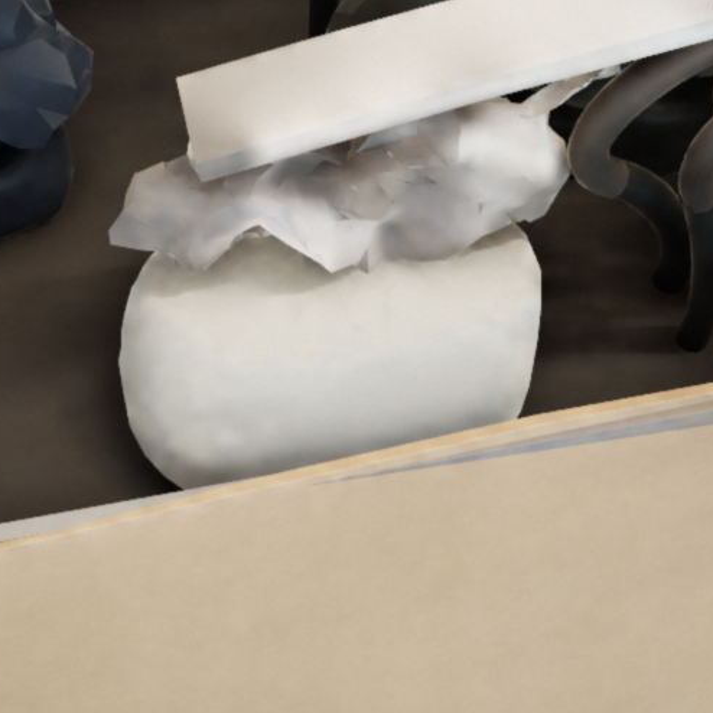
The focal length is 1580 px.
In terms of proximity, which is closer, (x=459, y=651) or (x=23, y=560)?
(x=23, y=560)

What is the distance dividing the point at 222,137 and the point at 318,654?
8.4cm

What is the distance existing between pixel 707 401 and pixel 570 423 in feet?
0.07

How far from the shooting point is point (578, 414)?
0.799 feet

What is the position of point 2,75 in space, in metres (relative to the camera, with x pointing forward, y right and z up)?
(0.274, -0.061, 0.049)

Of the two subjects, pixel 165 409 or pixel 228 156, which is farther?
pixel 165 409

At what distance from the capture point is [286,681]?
25.6 centimetres

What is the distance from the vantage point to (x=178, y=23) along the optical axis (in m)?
0.34

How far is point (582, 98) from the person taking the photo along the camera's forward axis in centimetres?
29.1

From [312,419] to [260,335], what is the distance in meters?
0.02

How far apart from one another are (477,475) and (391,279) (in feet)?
0.14

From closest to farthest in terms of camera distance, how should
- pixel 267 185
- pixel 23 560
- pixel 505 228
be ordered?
pixel 23 560, pixel 267 185, pixel 505 228

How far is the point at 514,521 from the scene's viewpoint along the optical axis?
0.25 metres

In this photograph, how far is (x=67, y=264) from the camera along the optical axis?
30.0cm

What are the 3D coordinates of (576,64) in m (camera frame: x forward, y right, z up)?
(0.240, 0.033, 0.044)

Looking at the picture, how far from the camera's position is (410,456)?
239 mm

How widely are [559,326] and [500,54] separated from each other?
0.07 meters

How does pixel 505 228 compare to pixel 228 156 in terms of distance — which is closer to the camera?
pixel 228 156

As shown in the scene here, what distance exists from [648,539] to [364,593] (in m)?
0.05

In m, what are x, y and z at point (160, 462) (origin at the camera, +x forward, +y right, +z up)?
(0.270, -0.033, -0.018)

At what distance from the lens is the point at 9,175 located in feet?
0.95

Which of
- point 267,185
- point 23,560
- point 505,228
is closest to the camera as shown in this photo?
point 23,560

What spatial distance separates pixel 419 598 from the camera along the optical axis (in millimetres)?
254
